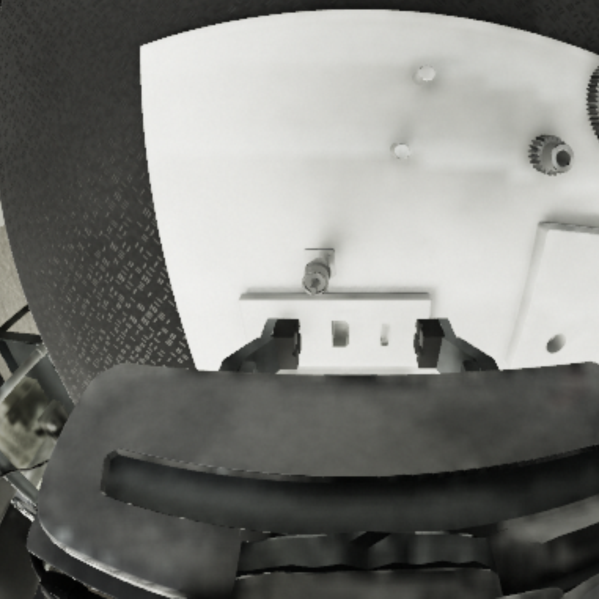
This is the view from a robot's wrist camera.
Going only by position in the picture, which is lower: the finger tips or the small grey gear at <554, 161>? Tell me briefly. The finger tips are lower in the picture.
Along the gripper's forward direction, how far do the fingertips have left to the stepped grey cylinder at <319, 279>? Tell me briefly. Something like 22 mm.
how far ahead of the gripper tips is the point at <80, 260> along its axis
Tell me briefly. 55 mm or so.
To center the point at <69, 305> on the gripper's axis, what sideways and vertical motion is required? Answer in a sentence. The sideways and vertical offset from the gripper's axis to the point at <69, 305> is 244 mm to the left and 22 mm down.
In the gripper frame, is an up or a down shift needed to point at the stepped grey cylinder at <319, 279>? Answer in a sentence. To aim directly at the stepped grey cylinder at <319, 279>, the end effector must shift, in its own frame, up.
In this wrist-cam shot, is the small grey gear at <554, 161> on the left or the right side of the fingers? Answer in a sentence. I'd say right.
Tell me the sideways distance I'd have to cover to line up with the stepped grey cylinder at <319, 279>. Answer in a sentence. That's 19 mm to the left.
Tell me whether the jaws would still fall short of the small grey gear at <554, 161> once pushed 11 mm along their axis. Yep.
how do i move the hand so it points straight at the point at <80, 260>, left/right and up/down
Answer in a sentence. Move 209 mm to the left and 18 mm up.
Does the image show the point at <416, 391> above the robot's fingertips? Nope.
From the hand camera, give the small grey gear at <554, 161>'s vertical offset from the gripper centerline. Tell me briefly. Roughly 82 mm up.
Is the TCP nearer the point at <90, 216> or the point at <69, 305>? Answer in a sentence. Closer one's the point at <90, 216>.
